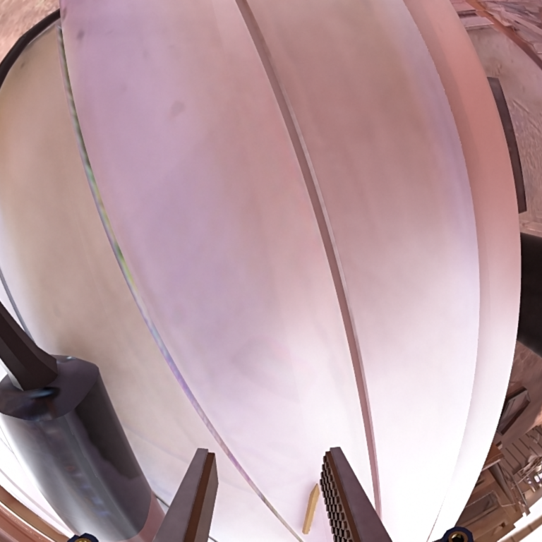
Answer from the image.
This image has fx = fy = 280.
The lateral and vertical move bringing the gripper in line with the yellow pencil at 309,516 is 3.1cm right and 9.4cm down.
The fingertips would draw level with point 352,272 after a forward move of 0.8cm.
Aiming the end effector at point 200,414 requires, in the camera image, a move up.
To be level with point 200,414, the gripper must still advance 2.1cm.
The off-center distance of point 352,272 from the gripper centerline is 3.1cm right.
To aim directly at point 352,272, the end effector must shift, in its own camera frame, up.
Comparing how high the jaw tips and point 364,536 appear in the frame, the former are higher.
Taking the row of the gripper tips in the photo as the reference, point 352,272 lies above it.
